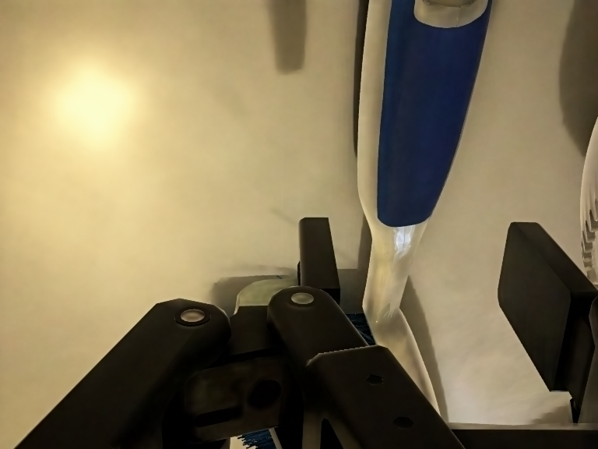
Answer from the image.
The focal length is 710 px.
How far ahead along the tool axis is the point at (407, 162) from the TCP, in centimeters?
I'd say 1.7 centimeters.
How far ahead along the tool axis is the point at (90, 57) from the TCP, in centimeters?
I'd say 2.1 centimeters.
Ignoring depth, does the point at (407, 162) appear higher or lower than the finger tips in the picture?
In the picture, the point at (407, 162) appears higher than the finger tips.
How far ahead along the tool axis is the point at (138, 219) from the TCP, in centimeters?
I'd say 4.0 centimeters.
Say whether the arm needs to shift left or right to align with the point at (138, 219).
Hmm, left.
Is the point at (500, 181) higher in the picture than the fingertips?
Yes.
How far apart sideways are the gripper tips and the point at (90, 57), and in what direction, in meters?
Roughly 0.076 meters to the left.
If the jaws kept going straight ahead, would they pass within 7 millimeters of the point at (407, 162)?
No.
